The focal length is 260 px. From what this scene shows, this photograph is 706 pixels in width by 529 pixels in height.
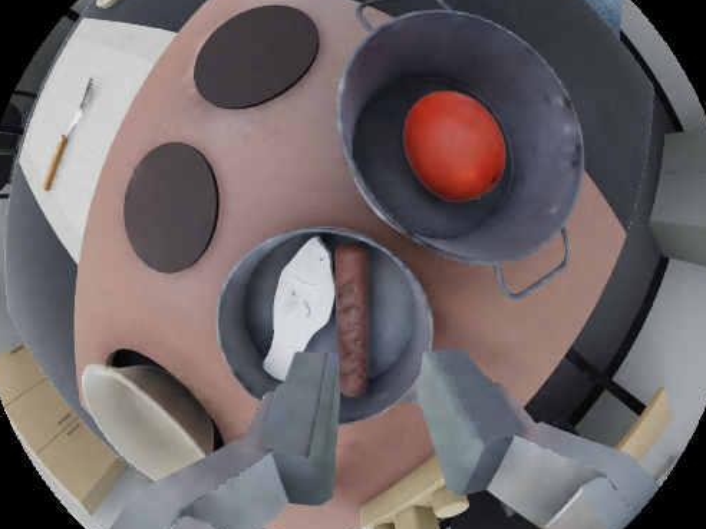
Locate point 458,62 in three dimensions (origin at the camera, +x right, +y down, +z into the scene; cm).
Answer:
(6.2, -11.9, 11.4)

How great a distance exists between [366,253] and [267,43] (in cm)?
16.7

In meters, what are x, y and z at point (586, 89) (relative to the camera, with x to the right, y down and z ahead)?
(0.273, -0.204, 0.168)

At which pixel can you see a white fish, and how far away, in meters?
[313,274], 0.148 meters

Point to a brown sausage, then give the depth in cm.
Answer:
(347, 297), 14.4 cm

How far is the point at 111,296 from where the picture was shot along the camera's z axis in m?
0.174

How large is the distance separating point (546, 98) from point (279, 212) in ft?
0.569

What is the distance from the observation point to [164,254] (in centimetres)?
16.2

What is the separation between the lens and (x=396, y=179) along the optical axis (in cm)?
14.9

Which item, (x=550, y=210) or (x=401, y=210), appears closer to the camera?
(x=550, y=210)

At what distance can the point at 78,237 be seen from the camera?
203mm

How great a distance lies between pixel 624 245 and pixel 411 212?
6.172ft

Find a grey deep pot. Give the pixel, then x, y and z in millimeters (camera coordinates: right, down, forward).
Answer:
(524,102), at (100, -94, 109)

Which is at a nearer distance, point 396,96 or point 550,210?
point 550,210

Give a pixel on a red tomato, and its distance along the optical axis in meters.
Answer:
(438, 152), 0.107 meters

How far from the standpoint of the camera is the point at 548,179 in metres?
0.110

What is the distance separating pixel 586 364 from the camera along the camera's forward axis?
3.455ft

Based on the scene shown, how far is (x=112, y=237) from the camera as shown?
0.537 ft

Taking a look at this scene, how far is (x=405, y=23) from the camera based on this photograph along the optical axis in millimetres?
79

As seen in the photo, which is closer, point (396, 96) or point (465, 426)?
point (465, 426)

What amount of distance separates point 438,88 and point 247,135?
130 millimetres
